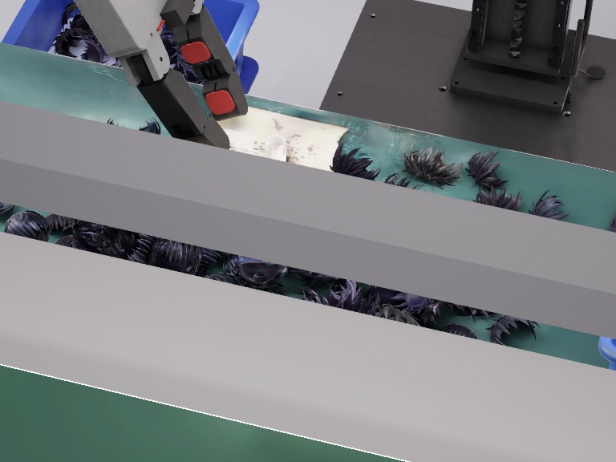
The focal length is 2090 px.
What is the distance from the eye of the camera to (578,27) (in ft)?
9.811

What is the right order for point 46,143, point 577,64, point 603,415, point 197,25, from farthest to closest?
point 577,64 > point 197,25 > point 46,143 > point 603,415

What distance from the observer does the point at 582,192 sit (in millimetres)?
2532

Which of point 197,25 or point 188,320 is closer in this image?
point 188,320

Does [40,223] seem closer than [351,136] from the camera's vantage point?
Yes

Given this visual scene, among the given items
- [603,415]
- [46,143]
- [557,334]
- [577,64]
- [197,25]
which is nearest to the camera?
[603,415]

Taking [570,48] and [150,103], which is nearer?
[150,103]

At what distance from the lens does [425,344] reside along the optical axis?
948 millimetres

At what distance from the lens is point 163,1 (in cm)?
244.6

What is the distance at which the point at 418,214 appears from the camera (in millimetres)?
968

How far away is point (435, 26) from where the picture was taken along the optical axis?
321.4 cm

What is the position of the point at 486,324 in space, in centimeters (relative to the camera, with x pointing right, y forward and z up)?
(20.1, 236.2, -10.5)

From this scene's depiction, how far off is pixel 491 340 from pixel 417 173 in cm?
27.3

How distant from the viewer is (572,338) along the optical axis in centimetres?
235.1

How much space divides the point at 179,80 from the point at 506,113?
759 mm

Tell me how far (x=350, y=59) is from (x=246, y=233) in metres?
2.190

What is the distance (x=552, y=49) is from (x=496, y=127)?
0.139m

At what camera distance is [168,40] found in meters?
2.873

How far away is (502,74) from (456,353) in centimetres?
219.4

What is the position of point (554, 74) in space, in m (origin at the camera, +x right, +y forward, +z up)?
(0.361, 3.062, 0.228)

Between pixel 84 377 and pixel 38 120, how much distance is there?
13.6 cm

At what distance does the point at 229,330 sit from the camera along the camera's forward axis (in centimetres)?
95.0

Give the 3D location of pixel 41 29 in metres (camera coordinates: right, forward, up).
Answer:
(-0.370, 2.906, 0.280)
